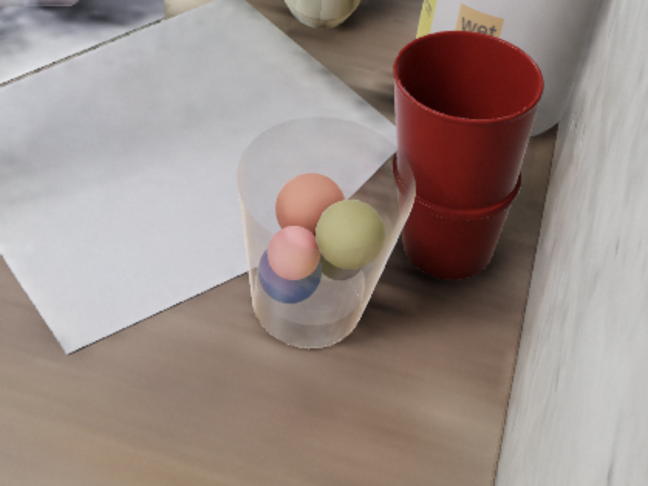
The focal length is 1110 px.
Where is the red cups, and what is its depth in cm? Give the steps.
Location: (466, 172)
Opposite edges: (468, 30), (468, 277)
Span in pixels = 277 - 30 = 247 px
Physical span: about 14.5 cm
Depth = focal length * physical span / span in pixels = 1110 * 14.5 / 247 = 65.2 cm
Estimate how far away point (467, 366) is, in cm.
61.1
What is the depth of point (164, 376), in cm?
59.8
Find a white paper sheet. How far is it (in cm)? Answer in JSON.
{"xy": [96, 232], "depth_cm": 67.5}
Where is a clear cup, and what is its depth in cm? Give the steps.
Location: (325, 297)
Opposite edges: (260, 323), (355, 122)
Span in pixels = sqrt((355 - 260)^2 + (323 - 122)^2) = 222 px
Physical span: about 12.3 cm
Depth = focal length * physical span / span in pixels = 1110 * 12.3 / 222 = 61.5 cm
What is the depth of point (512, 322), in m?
0.64
